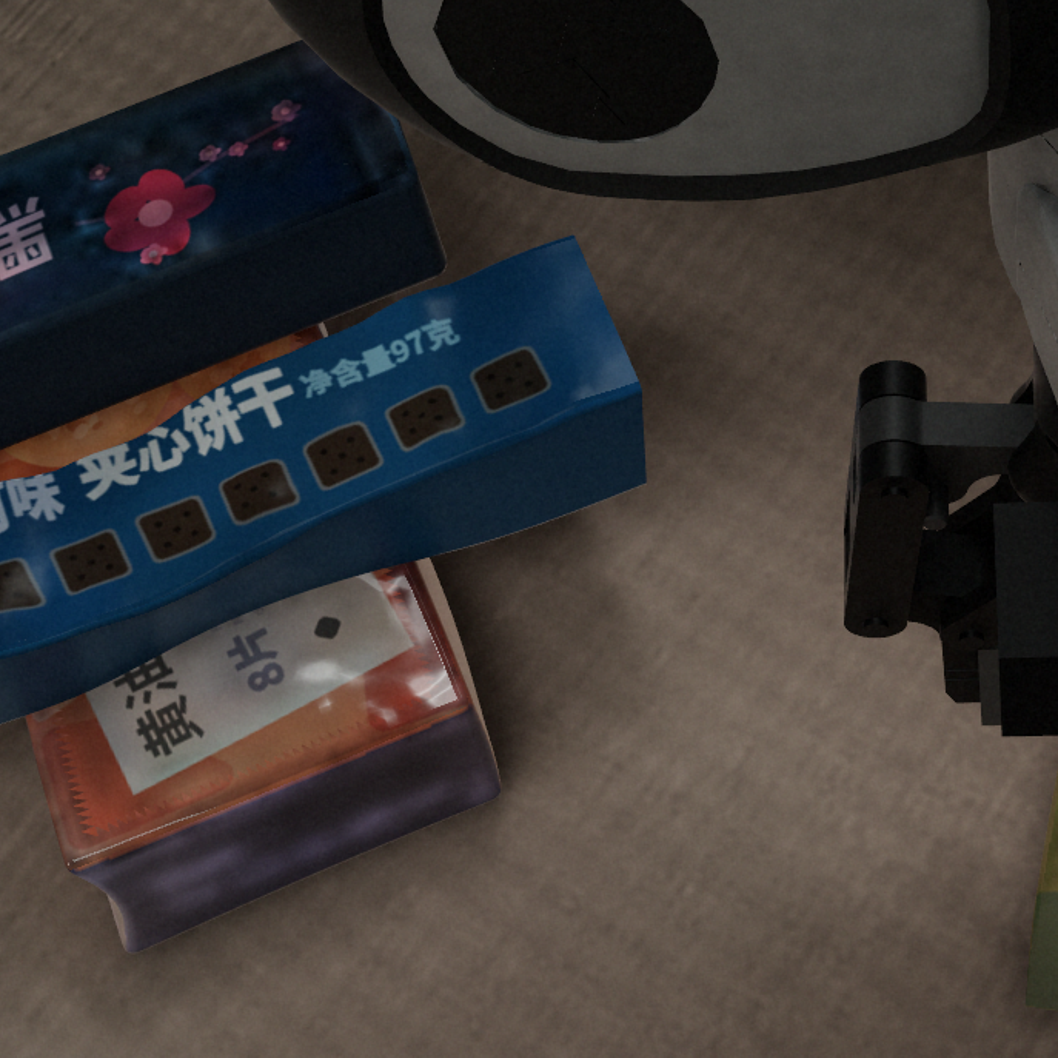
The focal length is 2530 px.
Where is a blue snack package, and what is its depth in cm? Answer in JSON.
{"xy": [33, 593], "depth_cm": 53.7}
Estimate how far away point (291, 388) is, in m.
0.55
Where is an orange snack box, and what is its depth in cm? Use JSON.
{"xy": [378, 710], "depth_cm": 55.2}
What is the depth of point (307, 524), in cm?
53.8
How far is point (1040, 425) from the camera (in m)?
0.43
